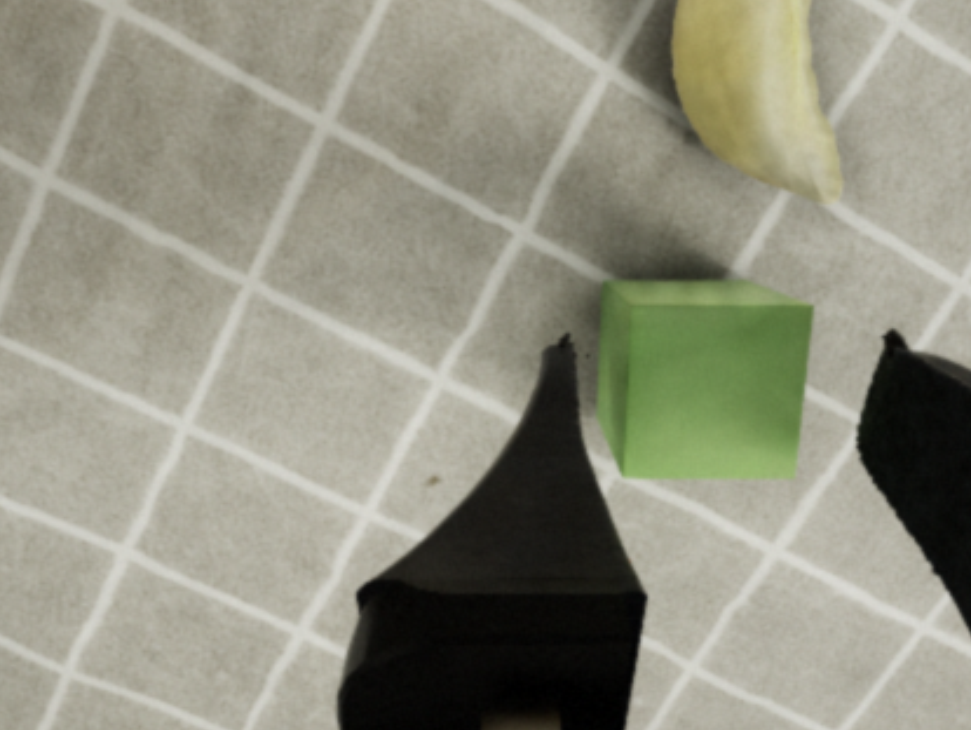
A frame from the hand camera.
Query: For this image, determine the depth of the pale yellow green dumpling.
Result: 117 mm
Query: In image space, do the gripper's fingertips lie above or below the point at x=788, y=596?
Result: above
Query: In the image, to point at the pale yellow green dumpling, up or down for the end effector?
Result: up
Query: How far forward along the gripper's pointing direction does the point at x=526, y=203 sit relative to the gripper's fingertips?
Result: 39 mm
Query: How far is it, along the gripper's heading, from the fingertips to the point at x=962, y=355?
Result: 29 mm
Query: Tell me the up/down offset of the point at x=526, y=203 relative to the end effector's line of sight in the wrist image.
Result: 23 mm up
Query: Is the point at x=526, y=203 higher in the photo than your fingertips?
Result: yes
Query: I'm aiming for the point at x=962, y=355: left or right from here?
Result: right
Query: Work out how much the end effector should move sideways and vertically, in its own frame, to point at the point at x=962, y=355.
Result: 68 mm right and 12 mm down
